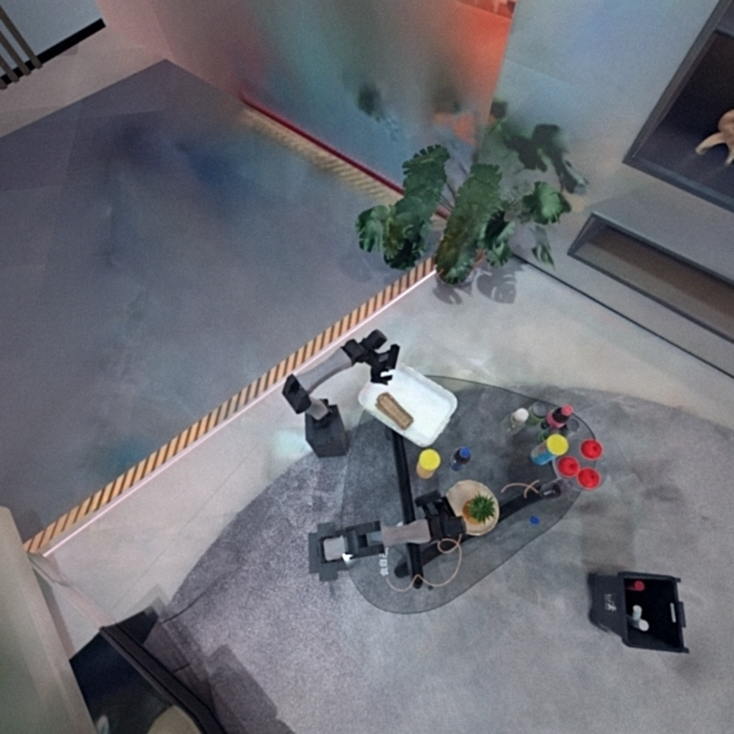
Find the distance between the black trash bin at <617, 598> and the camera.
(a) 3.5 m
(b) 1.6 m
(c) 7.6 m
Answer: b
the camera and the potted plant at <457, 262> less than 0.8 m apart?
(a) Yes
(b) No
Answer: b
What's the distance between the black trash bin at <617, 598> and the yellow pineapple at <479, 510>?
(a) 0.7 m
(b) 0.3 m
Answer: a
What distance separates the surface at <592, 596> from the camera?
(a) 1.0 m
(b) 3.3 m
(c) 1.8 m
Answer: c
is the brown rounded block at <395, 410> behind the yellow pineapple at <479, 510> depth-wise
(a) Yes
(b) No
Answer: a
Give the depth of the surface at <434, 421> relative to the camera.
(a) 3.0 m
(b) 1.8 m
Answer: b
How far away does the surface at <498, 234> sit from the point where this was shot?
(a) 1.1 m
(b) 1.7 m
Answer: b
